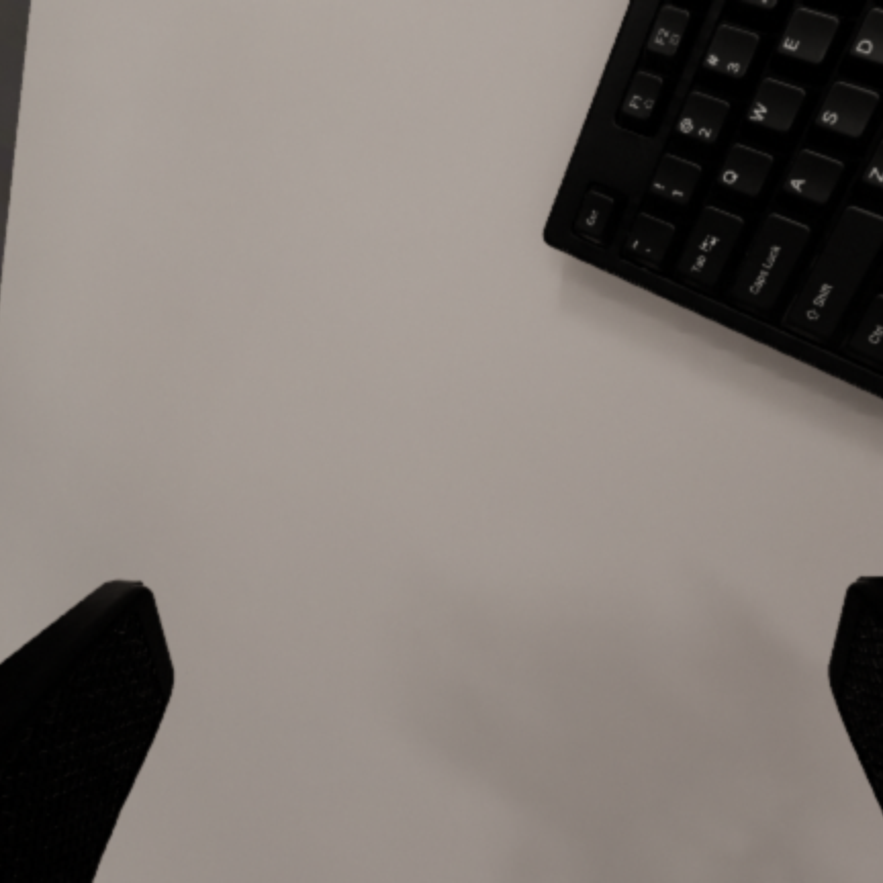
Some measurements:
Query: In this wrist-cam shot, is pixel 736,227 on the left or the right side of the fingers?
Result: right
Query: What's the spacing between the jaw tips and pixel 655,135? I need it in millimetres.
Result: about 191 mm
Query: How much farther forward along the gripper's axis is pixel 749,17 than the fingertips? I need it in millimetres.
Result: about 174 mm
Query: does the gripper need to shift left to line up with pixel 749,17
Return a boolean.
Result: false
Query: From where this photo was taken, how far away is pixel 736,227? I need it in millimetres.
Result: about 225 mm
